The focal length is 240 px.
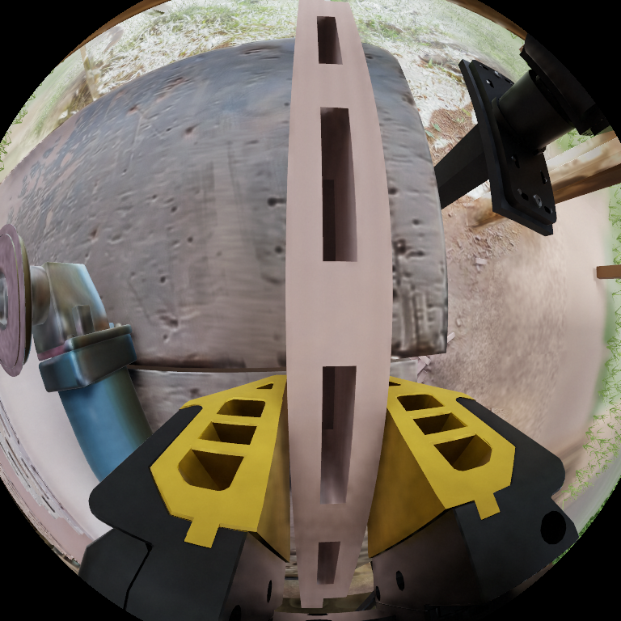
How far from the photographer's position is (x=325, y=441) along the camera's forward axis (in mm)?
89

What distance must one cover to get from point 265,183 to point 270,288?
2.77 inches

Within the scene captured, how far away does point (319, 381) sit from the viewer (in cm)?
5.2

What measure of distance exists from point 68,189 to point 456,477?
1.087ft

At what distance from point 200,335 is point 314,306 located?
12.2cm

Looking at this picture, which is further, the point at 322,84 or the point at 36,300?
the point at 36,300

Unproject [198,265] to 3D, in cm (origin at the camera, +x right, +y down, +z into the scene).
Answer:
(-7.3, -2.9, 14.5)

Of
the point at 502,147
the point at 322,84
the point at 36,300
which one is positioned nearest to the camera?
the point at 322,84

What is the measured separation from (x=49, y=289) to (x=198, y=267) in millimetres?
101

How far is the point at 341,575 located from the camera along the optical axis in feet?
0.186

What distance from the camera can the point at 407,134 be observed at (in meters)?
0.142

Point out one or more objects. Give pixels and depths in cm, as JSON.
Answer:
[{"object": "pinkish brown slotted tile", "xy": [340, 130], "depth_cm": 5.9}]

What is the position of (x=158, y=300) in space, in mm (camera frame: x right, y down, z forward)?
(-105, -7, 146)

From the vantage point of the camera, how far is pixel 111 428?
99mm

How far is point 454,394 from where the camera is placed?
0.184ft

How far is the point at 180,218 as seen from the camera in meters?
0.143

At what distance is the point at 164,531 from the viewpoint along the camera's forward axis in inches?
0.67
